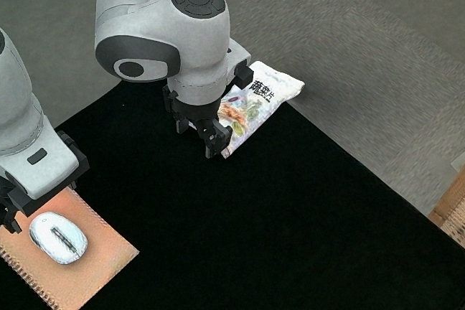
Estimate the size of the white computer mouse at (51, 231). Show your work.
Real span ≈ 9.7 cm
Edges: (35, 218), (81, 256)
Span in pixels = √((81 - 35)² + (256 - 218)²) = 60 px
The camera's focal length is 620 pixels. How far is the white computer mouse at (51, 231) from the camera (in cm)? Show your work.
Depth = focal length × real span / span in pixels = 620 × 9.7 / 60 = 100.2 cm
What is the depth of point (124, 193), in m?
1.027
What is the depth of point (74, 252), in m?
0.934
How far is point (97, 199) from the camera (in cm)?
101.6
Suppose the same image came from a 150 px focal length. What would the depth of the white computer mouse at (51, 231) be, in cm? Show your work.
Depth = focal length × real span / span in pixels = 150 × 9.7 / 60 = 24.2 cm
